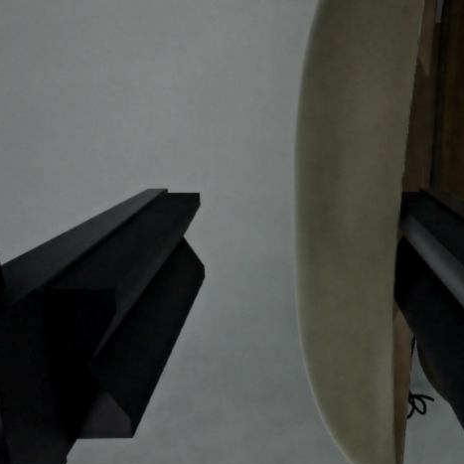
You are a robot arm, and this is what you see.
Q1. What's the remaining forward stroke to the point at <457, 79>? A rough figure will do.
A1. ~0.06m

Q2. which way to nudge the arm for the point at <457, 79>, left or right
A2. right

